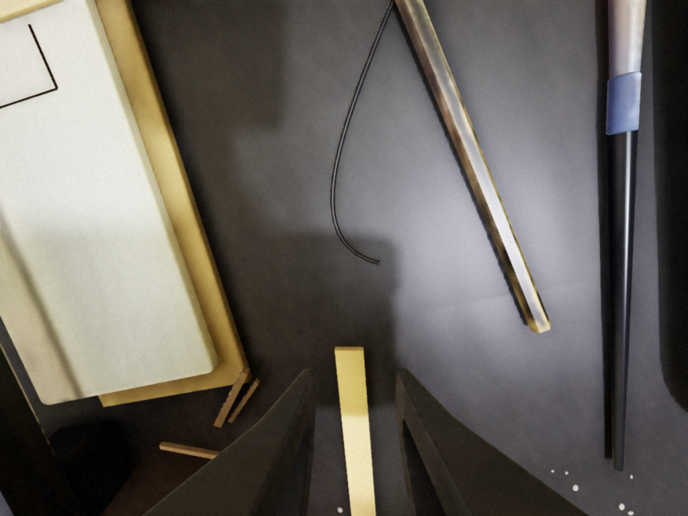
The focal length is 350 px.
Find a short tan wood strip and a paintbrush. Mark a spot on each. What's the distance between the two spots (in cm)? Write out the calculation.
Short tan wood strip: at (351, 371), depth ~ 13.6 cm
Paintbrush: at (620, 132), depth ~ 10.6 cm
Difference in the image plane ~ 11.5 cm
Depth difference = 13.6 - 10.6 = 3.0 cm
Distance = sqrt(difference in the image plane**2 + depth difference**2) = sqrt(11.5**2 + 3.0**2) = 11.9 cm
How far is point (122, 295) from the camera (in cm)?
12.5
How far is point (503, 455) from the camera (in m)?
0.06
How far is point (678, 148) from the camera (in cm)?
11.3
